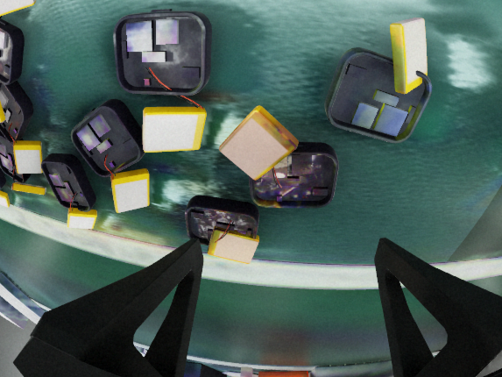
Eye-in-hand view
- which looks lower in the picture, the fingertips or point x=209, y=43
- The fingertips are lower in the picture.
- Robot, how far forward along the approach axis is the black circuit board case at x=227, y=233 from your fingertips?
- Still 5.3 centimeters.
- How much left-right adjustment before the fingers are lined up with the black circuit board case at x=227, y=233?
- 4.2 centimeters to the left, roughly.
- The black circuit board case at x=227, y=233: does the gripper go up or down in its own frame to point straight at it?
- It's down in the gripper's frame.
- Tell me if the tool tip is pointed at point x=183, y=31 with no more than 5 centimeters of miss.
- no
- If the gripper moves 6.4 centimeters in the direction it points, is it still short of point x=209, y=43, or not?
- no
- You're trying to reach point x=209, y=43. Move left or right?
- Pretty sure it's left.
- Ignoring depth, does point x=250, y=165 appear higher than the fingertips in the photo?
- Yes.
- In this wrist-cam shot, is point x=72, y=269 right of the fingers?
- no
